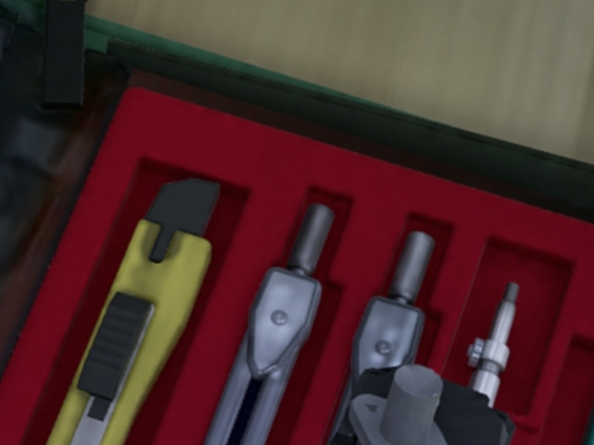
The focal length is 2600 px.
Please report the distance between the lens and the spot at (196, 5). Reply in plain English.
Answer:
The spot at (196, 5) sits 59.5 cm from the camera.
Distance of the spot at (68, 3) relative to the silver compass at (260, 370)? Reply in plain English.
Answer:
A straight line from the silver compass at (260, 370) to the spot at (68, 3) would be 10.4 cm long.
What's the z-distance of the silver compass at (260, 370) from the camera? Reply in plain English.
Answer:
The camera sees the silver compass at (260, 370) at a depth of 53.2 cm.
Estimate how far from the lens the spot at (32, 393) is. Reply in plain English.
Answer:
Measured from the camera, the spot at (32, 393) is 53.0 cm away.
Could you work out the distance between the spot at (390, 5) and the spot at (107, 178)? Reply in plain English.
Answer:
Between the spot at (390, 5) and the spot at (107, 178), the distance is 8.5 cm.
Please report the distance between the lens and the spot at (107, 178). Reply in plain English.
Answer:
The estimated depth of the spot at (107, 178) from the camera is 55.5 cm.
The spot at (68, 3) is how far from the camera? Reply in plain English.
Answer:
From the lens, the spot at (68, 3) is about 58.3 cm away.
